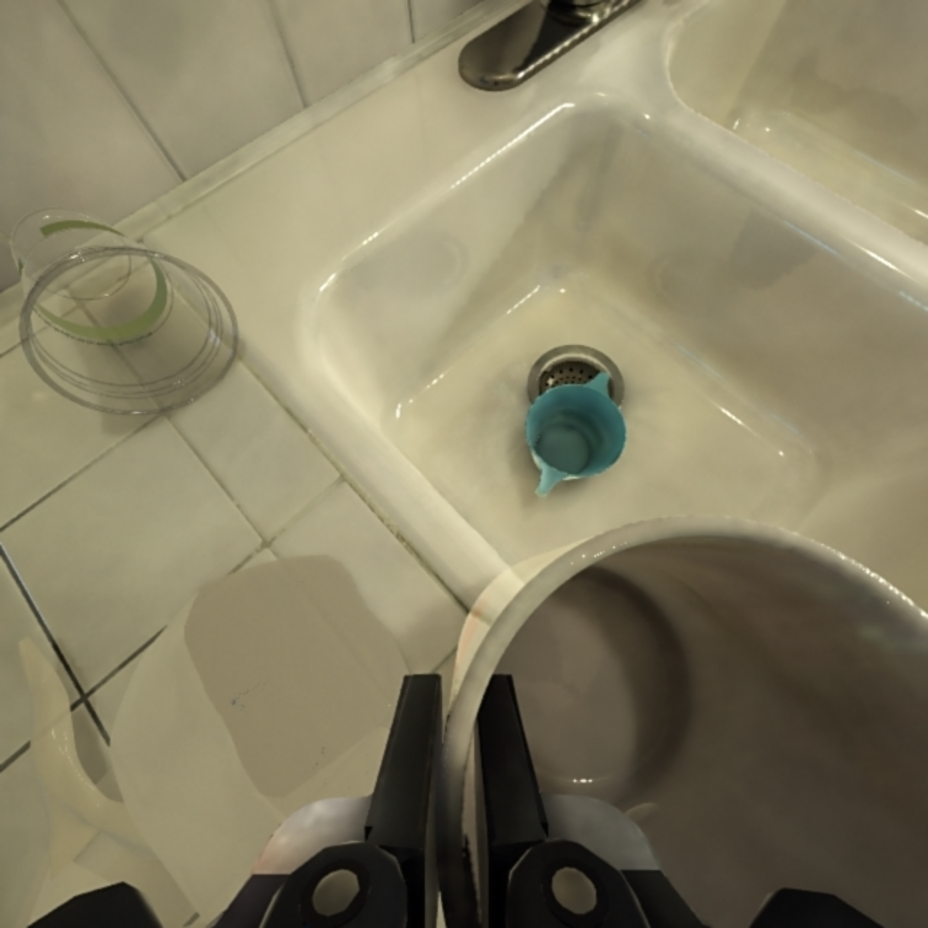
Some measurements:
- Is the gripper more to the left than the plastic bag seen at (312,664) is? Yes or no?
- No.
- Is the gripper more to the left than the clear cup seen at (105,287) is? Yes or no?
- No.
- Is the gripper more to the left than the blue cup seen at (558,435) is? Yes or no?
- Yes.
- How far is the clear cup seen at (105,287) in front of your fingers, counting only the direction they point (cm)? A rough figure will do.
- 20 centimetres from the fingertips.
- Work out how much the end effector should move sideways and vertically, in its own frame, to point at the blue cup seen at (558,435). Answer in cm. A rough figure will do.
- It's 11 centimetres right and 7 centimetres up.
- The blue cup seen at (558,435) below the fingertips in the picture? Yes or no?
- No.
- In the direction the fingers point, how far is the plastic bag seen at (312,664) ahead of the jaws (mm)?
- Roughly 122 millimetres ahead of the tips.
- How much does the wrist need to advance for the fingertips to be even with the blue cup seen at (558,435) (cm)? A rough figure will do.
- Close to 38 centimetres.
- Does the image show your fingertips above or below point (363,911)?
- The fingertips appear above point (363,911) in the image.
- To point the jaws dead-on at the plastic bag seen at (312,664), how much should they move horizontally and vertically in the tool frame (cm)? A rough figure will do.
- Move 8 centimetres left and 5 centimetres down.
